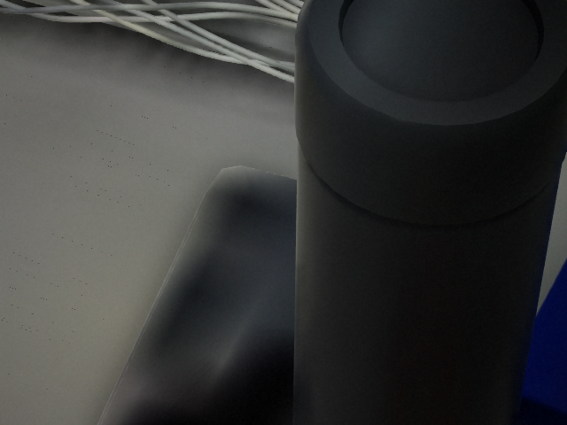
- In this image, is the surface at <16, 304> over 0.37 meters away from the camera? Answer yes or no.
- Yes
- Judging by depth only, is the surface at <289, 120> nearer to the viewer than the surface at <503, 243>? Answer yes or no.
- No
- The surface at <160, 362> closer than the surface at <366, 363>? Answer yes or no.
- No
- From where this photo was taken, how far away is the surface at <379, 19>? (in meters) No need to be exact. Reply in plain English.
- The camera is 0.48 meters from the surface at <379, 19>.
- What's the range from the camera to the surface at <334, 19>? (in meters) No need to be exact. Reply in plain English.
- It's roughly 0.48 meters from the lens.
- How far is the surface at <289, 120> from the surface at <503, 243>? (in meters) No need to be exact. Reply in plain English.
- That's roughly 0.28 meters.
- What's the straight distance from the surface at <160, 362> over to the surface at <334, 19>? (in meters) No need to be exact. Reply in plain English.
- It comes to 0.24 meters.
